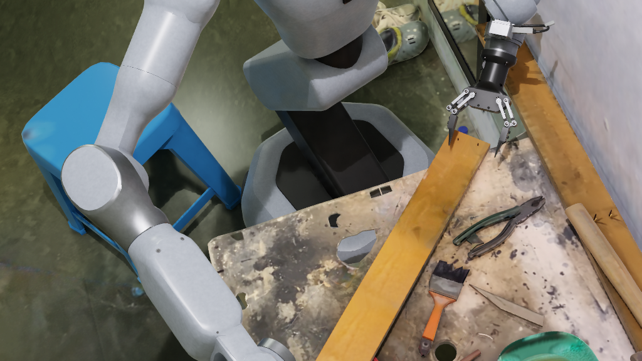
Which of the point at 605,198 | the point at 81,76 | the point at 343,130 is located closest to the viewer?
the point at 605,198

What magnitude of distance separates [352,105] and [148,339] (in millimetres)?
882

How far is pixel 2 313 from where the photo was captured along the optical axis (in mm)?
2211

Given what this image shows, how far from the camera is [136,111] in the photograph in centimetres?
104.6

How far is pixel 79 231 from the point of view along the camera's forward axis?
2305 mm

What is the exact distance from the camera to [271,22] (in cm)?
270.0

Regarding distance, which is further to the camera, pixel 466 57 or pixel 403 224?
pixel 466 57

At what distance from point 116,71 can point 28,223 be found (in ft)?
2.258

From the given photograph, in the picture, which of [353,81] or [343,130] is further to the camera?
[343,130]

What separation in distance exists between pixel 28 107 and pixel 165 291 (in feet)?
6.440

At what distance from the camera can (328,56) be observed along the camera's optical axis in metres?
1.371

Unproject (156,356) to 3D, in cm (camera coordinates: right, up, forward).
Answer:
(-46.2, -49.5, 205.7)

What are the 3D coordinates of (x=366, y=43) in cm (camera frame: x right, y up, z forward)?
(8.7, 26.3, 140.9)

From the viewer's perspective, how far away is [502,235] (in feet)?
4.474

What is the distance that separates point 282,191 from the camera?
191.6 cm

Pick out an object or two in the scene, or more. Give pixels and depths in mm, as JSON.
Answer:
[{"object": "grey clog", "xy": [394, 42], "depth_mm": 2478}, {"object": "pliers", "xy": [520, 213], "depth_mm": 1382}, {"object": "wood wedge", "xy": [506, 304], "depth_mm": 1305}, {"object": "orange paintbrush", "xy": [452, 283], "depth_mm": 1330}]

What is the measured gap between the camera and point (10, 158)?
8.327 feet

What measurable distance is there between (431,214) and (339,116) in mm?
481
